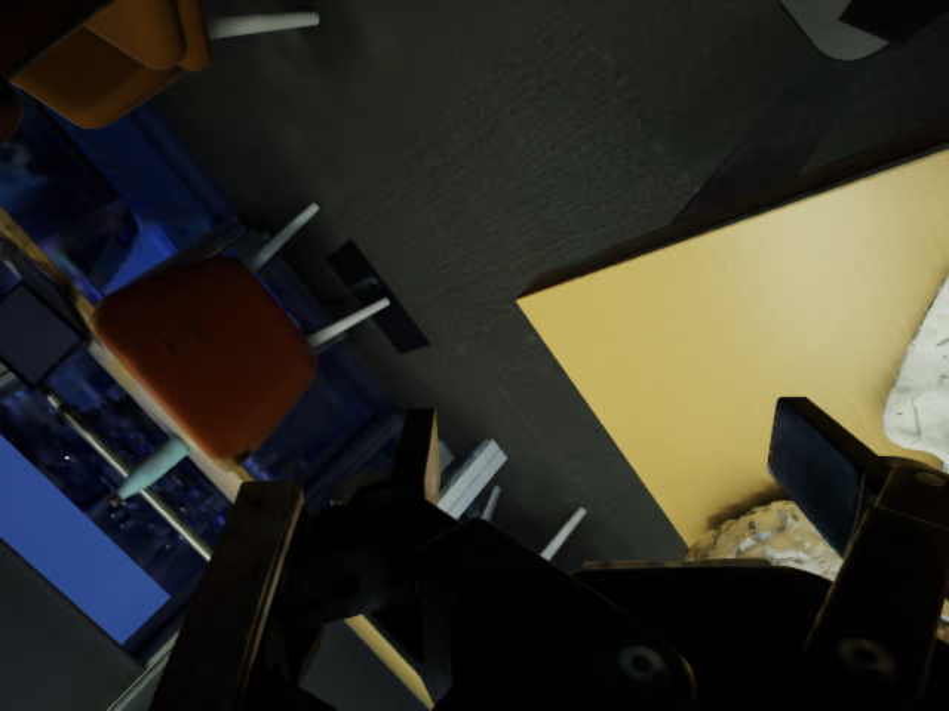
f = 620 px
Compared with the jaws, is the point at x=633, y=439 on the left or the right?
Right.
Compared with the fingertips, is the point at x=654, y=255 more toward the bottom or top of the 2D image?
The point at x=654, y=255 is nearer the top of the 2D image than the fingertips.
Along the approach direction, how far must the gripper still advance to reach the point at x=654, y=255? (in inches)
Approximately 8.1 in.
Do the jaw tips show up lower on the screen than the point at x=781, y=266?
Yes.
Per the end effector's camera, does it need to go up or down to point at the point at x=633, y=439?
Down, toward the point at x=633, y=439.
